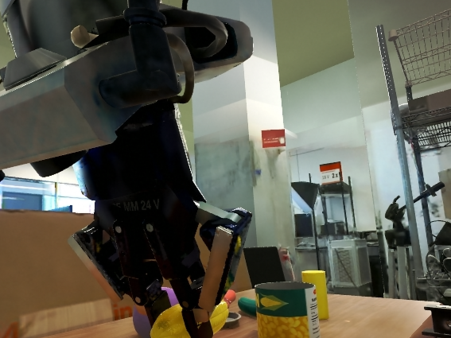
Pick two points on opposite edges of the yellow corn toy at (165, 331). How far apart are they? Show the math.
True size ≈ 2.4 cm
Edges: (151, 336), (185, 326)
Apparent size = sqrt((185 - 151)^2 + (336 - 326)^2) = 35 px
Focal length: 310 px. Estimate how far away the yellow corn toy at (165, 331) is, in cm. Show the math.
Depth = focal length * true size / apparent size = 310 * 2.4 / 35 = 21.3 cm
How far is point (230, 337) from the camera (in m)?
0.348
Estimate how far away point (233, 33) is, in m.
0.176
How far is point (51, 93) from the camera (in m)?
0.076
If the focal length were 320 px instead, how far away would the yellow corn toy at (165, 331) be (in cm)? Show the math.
Depth = focal length * true size / apparent size = 320 * 2.4 / 35 = 21.9 cm
